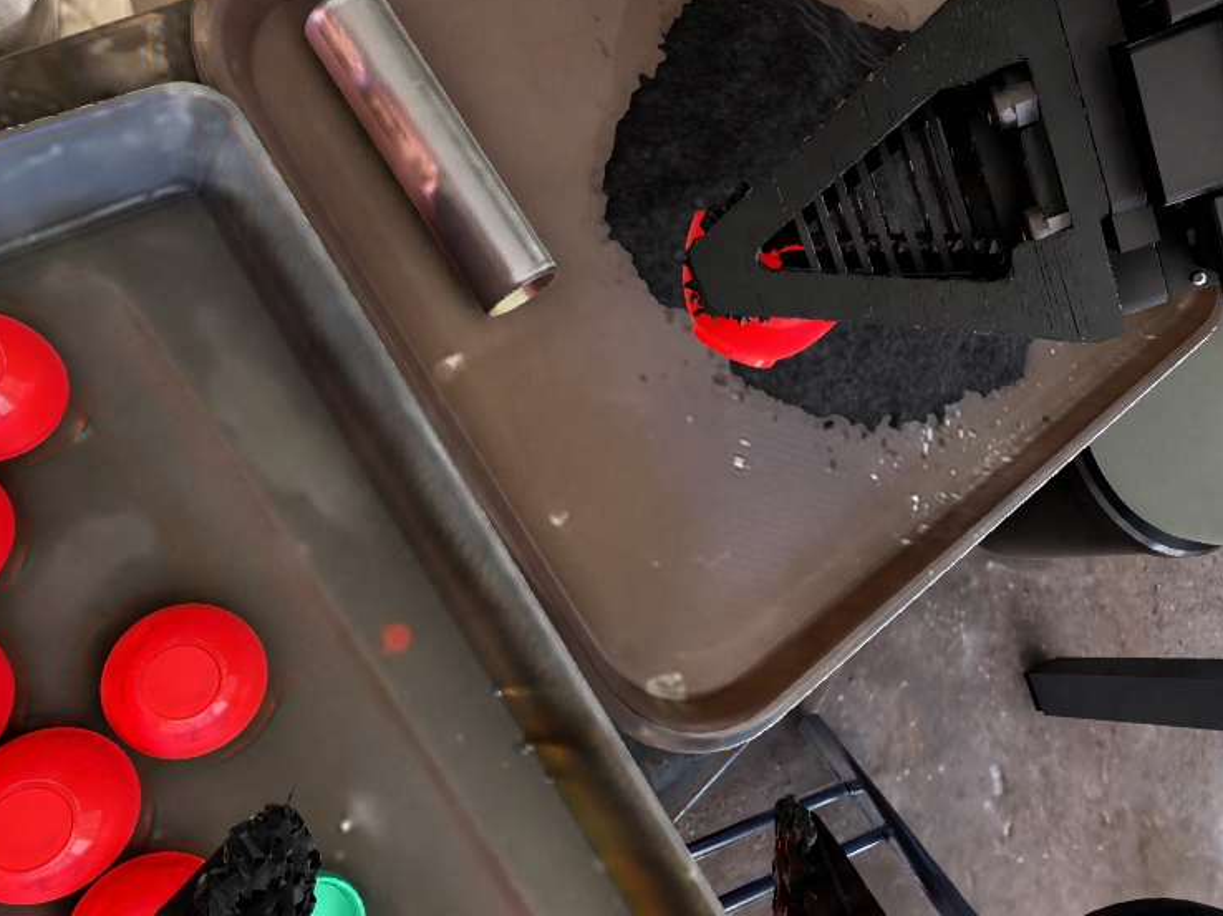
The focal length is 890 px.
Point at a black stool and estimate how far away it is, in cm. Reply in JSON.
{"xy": [869, 802], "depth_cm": 68.1}
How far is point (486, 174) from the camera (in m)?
0.285
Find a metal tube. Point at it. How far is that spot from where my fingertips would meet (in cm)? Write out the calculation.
Where the fingertips would meet: at (539, 836), depth ≈ 10.4 cm
Metal tube: at (393, 113), depth ≈ 28.0 cm
Forward = object depth - fingertip depth = 28.0 - 10.4 = 17.6 cm
Right of the fingertips ≈ -6.2 cm
Down from the fingertips ≈ -15.0 cm
Distance = sqrt(forward^2 + right^2 + down^2) = sqrt(17.6^2 + (-6.2)^2 + (-15.0)^2) = 23.9 cm
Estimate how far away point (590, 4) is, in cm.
34.7
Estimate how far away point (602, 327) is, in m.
0.319
